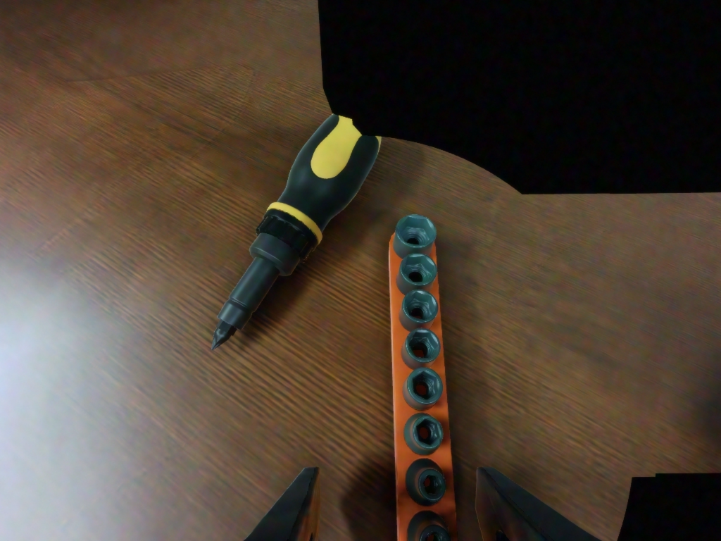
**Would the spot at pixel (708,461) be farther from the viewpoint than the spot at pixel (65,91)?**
No.

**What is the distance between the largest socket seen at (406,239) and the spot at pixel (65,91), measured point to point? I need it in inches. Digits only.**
8.9

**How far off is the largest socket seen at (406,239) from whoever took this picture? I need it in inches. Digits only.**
5.3

